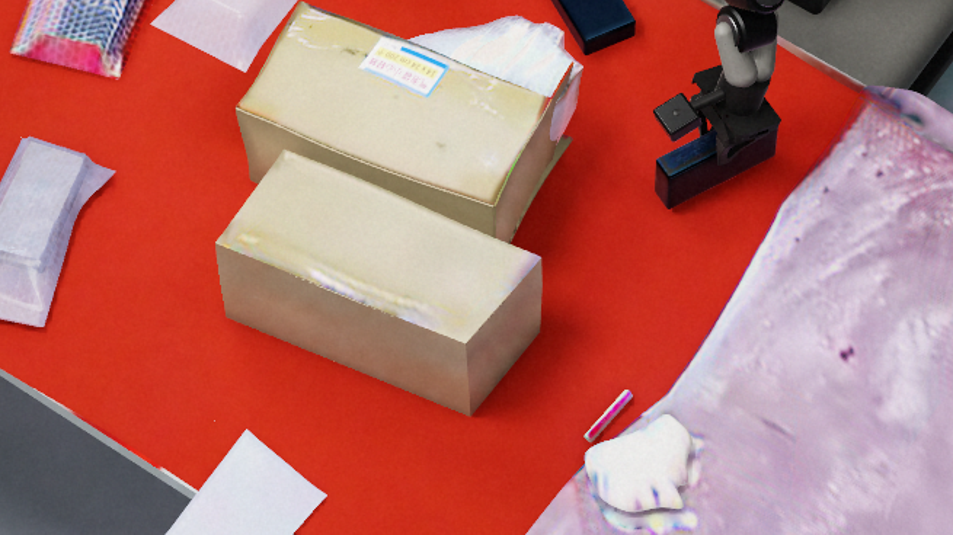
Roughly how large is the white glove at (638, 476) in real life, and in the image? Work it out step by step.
Physical size ~ 11.3 cm
Edges: (598, 494), (688, 454)
Size in the image = sqrt((688 - 598)**2 + (494 - 454)**2) = 98 px
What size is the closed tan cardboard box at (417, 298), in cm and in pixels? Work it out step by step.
Physical size ~ 37.3 cm
Edges: (230, 222), (529, 344)
Size in the image = sqrt((529 - 230)**2 + (344 - 222)**2) = 323 px
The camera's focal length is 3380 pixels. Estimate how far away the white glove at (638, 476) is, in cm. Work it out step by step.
Distance from the camera = focal length * physical size / size in the image = 3380 * 11.3 / 98 = 389.7 cm
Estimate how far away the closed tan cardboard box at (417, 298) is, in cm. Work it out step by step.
Distance from the camera = focal length * physical size / size in the image = 3380 * 37.3 / 323 = 390.3 cm
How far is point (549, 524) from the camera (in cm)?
381.3
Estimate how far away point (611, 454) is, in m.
3.853
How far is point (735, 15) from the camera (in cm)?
388.7
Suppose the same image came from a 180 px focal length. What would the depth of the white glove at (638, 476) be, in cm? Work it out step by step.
Distance from the camera = focal length * physical size / size in the image = 180 * 11.3 / 98 = 20.8 cm
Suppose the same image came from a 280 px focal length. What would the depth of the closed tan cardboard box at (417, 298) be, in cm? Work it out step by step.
Distance from the camera = focal length * physical size / size in the image = 280 * 37.3 / 323 = 32.3 cm
